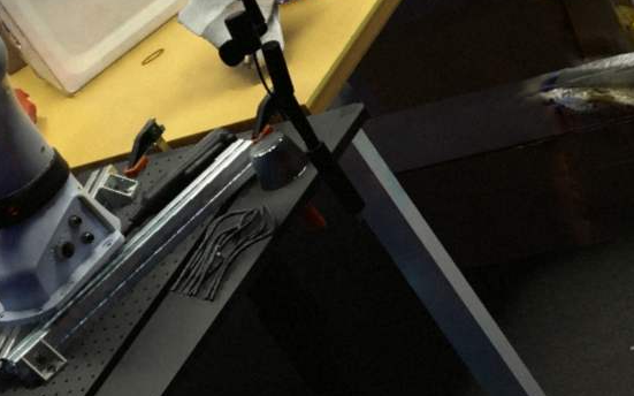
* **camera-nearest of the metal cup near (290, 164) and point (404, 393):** metal cup near (290, 164)
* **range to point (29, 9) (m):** 4.00
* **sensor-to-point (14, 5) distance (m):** 3.99
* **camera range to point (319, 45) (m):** 3.62
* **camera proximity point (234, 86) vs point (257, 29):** point (257, 29)
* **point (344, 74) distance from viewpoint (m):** 3.54
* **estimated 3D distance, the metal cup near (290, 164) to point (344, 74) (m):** 0.33
